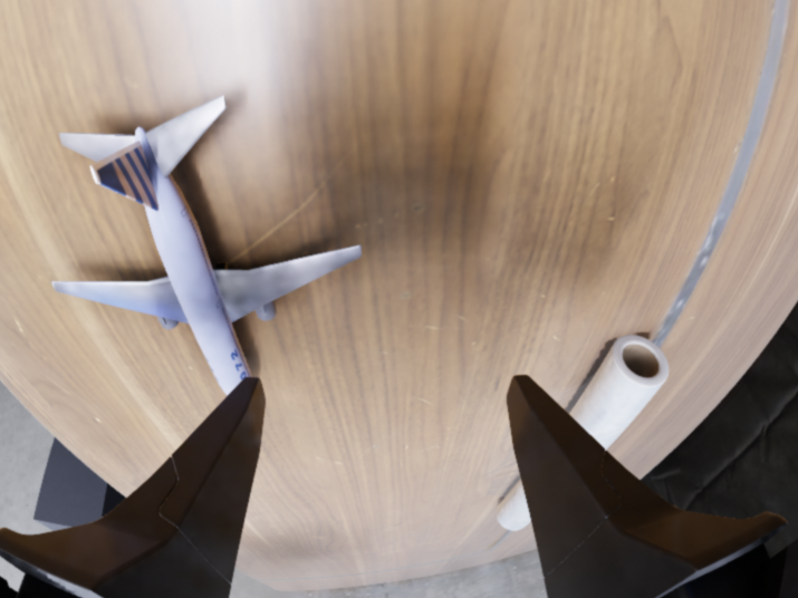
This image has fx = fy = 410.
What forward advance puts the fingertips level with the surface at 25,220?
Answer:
0.05 m
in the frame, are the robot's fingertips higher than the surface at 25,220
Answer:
no
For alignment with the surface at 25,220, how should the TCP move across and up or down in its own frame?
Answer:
0.15 m left / 0.04 m up
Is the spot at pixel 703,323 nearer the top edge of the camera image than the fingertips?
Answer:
yes
